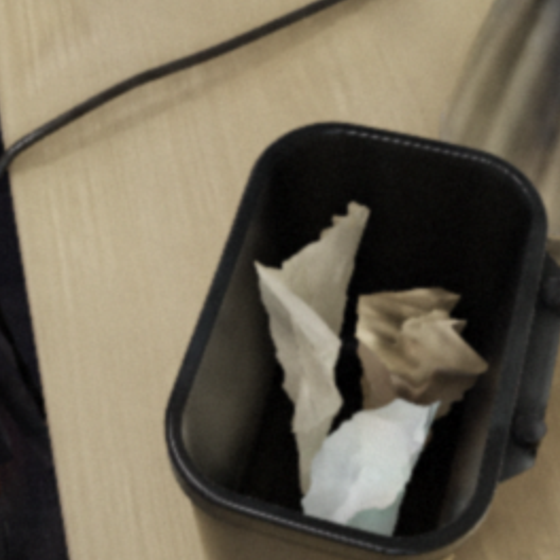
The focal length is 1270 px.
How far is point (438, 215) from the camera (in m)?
0.59
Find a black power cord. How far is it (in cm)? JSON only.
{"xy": [249, 35], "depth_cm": 79.4}
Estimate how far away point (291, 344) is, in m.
0.56
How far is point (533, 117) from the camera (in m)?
0.63
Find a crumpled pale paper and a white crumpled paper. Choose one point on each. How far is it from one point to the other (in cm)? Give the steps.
Crumpled pale paper: at (327, 261), depth: about 56.0 cm
White crumpled paper: at (385, 461), depth: about 51.6 cm
Offset in the image plane: about 8.4 cm
Depth offset = 56.0 - 51.6 = 4.4 cm
Total distance = sqrt(offset in the image plane^2 + depth offset^2) = sqrt(8.4^2 + 4.4^2) = 9.5 cm
